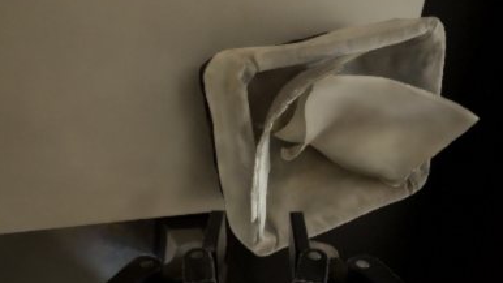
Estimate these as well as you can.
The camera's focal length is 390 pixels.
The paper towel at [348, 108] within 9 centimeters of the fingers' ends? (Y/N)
N.

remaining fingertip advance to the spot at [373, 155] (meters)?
0.13 meters forward.

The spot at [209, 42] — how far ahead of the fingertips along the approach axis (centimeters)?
14 centimeters from the fingertips.

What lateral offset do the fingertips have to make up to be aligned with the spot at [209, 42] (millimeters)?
Estimate: 39 millimeters left.

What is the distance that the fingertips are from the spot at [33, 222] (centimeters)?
Close to 19 centimeters.

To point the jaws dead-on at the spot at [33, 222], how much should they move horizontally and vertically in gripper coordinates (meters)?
It's 0.17 meters left and 0.04 meters down in the gripper's frame.

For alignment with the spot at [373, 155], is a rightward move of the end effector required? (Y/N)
Y.

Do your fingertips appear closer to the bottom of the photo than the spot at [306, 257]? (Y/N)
N.

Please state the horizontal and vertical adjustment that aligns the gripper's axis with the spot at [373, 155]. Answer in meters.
The alignment correction needed for the spot at [373, 155] in gripper coordinates is 0.10 meters right and 0.01 meters down.

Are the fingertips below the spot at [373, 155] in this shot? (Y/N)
Y.

